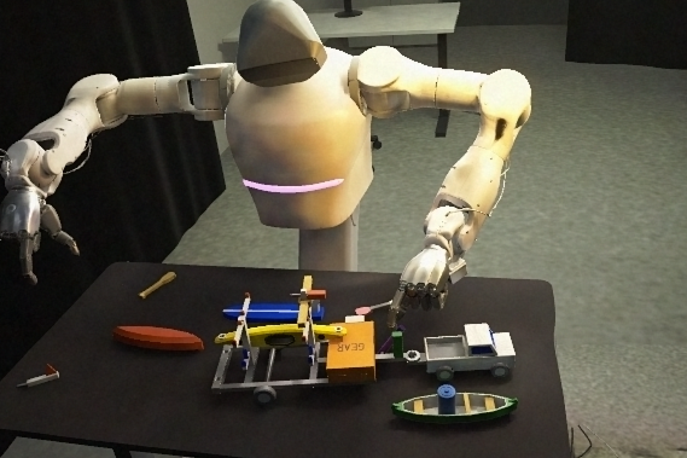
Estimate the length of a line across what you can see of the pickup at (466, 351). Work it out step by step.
Physical size ≈ 18.8 cm
Opposite edges: (420, 354), (514, 349)
Apparent size = √((514 - 420)² + (354 - 349)²) = 94 px
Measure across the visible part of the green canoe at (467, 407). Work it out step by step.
Physical size ≈ 22.8 cm
Opposite edges: (392, 411), (516, 405)
Apparent size = √((516 - 392)² + (411 - 405)²) = 124 px
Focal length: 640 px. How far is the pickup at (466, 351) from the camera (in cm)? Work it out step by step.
Depth = focal length × physical size / apparent size = 640 × 18.8 / 94 = 128.0 cm
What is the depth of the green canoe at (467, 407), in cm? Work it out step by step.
Depth = focal length × physical size / apparent size = 640 × 22.8 / 124 = 117.7 cm
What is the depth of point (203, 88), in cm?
154.9
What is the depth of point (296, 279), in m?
1.632
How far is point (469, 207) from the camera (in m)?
1.330
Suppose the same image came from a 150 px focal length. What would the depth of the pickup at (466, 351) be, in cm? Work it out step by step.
Depth = focal length × physical size / apparent size = 150 × 18.8 / 94 = 30.0 cm
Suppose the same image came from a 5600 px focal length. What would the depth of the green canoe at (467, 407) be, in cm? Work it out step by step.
Depth = focal length × physical size / apparent size = 5600 × 22.8 / 124 = 1029.7 cm
